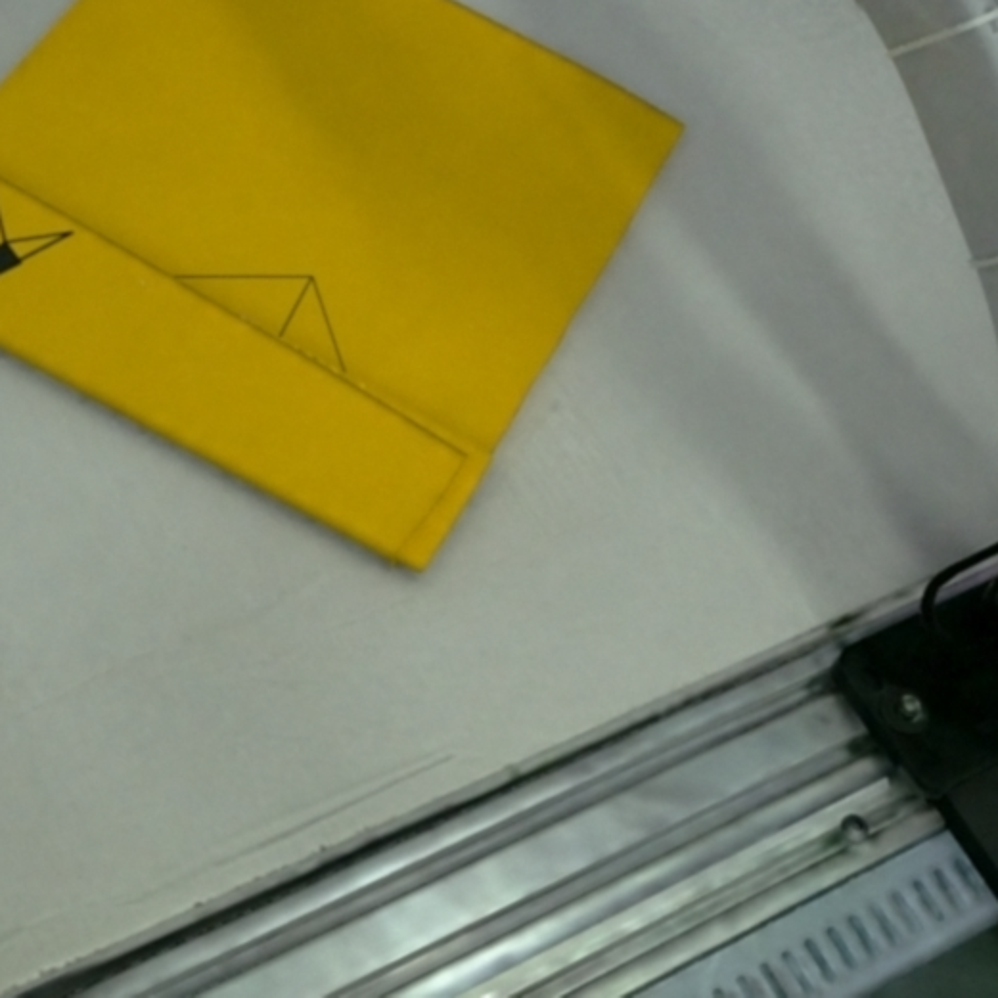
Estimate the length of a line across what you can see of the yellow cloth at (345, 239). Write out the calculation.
True size ≈ 27.5 cm
Edge pixels: (24, 57), (551, 356)
Size in the image = √((551 − 24)² + (356 − 57)²) = 606 px
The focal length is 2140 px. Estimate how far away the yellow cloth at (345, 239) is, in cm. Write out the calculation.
Depth = focal length × true size / size in the image = 2140 × 27.5 / 606 = 97.1 cm
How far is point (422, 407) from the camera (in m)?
0.912
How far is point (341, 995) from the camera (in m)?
0.771
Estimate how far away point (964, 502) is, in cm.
95.8
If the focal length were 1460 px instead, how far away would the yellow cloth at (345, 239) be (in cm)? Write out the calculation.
Depth = focal length × true size / size in the image = 1460 × 27.5 / 606 = 66.3 cm
